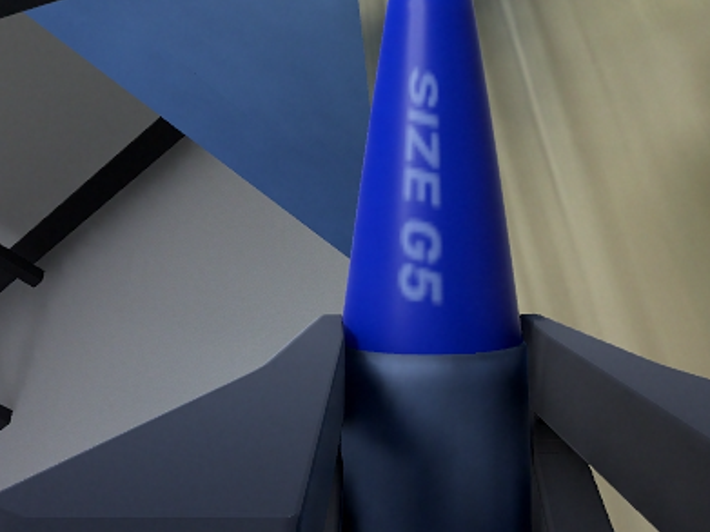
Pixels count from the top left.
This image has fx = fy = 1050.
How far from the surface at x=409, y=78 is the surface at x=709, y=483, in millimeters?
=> Around 61 mm, point to point.
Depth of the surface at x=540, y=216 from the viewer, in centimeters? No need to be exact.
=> Somewhere near 38 cm.
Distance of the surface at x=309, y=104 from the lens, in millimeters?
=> The camera is 638 mm from the surface at x=309, y=104.
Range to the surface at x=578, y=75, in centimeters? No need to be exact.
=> Around 41 cm.
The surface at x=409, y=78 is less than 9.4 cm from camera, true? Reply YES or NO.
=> NO
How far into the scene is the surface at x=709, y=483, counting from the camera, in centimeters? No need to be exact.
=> It's about 7 cm away.
